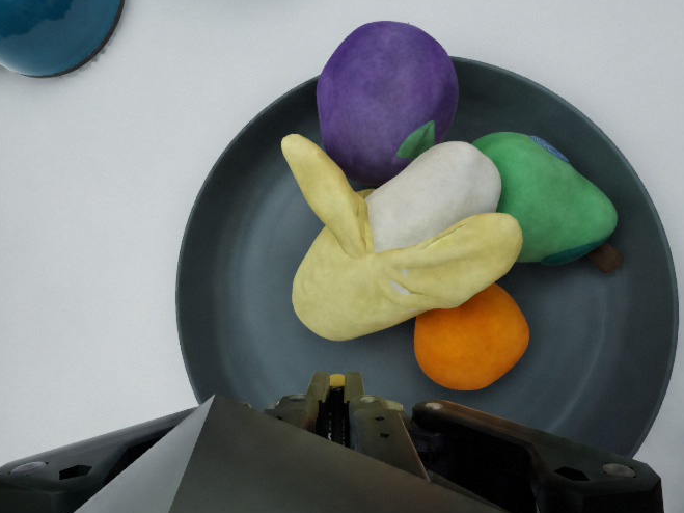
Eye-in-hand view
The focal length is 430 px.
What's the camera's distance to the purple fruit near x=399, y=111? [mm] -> ~169 mm
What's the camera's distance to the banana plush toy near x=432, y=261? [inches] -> ~6.3 in
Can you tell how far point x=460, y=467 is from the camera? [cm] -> ~12.4 cm
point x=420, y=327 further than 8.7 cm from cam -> yes
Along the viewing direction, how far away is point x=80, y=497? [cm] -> ~8.0 cm
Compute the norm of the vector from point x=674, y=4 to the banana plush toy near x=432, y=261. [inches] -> ~8.5 in
